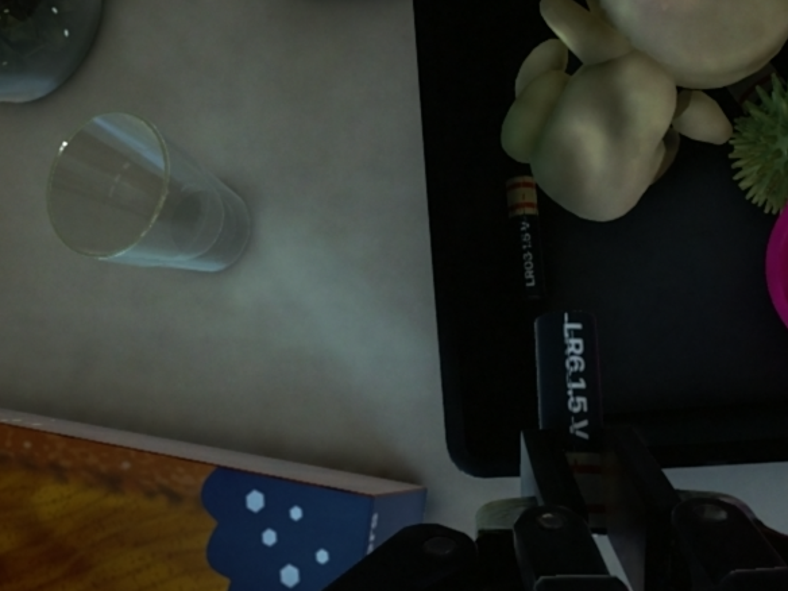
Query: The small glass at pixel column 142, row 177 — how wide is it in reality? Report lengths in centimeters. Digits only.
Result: 4.8
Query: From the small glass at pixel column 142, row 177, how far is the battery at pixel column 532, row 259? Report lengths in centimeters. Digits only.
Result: 15.5
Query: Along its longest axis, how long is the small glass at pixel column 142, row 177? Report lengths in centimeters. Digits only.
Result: 7.1
